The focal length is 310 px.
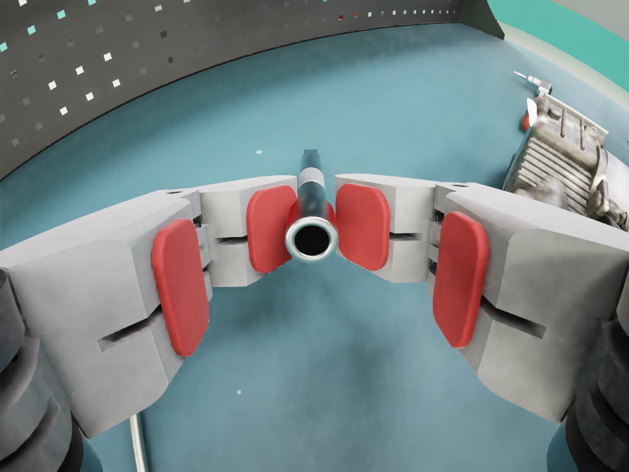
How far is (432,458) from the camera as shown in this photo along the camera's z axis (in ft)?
0.360

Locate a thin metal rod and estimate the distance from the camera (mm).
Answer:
(138, 446), 105 mm

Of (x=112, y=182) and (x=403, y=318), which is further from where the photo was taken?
(x=112, y=182)

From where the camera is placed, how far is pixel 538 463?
0.325 feet

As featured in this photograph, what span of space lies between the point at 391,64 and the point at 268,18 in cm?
18.9

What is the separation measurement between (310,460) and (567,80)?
2.548ft

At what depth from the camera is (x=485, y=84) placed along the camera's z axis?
0.357 m

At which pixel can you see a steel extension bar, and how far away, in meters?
(313,225), 0.096 meters

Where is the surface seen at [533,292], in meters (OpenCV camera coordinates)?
(0.039, 0.010, 0.045)

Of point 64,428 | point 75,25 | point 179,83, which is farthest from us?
point 179,83

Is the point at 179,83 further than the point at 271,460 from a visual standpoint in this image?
Yes

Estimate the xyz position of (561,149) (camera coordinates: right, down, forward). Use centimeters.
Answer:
(15.3, -5.3, 14.4)

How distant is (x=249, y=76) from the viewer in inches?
13.44

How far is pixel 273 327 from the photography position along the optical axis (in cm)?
15.3

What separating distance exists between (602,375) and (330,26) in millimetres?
558

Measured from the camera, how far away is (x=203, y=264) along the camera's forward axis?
0.096 m

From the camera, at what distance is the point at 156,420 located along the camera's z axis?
0.119m

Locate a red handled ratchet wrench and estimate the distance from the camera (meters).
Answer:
[545,86], 0.336 meters

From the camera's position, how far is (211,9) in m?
0.309

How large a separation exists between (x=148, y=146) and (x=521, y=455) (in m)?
0.357
